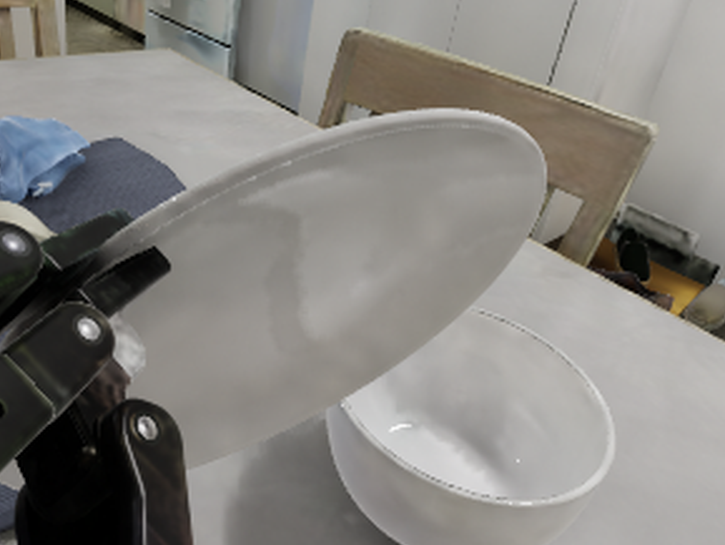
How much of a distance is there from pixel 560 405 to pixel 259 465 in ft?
0.59

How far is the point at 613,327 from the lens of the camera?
59.3 centimetres

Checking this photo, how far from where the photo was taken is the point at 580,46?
1.83 meters

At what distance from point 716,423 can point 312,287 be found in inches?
15.78

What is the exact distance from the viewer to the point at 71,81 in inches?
34.21

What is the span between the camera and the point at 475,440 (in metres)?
0.43

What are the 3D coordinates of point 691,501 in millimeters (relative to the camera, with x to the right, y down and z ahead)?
(202, 138, 443)

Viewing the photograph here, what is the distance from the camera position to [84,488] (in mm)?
104

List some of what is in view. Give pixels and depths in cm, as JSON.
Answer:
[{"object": "blue cloth", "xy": [13, 167], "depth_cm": 54.9}]

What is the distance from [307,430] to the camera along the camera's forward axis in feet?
1.39

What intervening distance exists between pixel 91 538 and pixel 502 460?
13.59 inches

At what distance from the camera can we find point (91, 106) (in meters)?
0.81

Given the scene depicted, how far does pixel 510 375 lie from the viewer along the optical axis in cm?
43.2

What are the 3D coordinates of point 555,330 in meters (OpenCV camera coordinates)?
(0.160, 0.044, 0.573)
